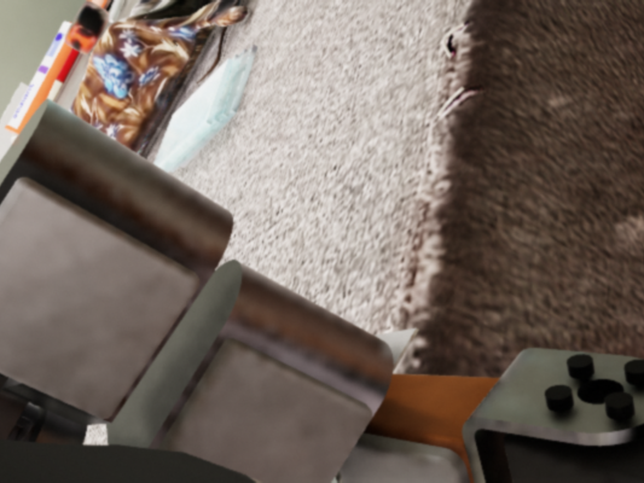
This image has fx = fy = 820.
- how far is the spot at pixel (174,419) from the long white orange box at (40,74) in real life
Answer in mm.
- around 1532 mm
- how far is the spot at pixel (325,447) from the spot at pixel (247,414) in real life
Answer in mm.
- around 14 mm
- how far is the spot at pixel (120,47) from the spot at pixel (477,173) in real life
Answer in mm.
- around 371 mm
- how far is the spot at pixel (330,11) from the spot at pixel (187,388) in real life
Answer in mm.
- around 275 mm
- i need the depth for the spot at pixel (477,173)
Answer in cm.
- around 21.9 cm
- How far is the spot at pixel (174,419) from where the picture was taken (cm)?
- around 11.4 cm
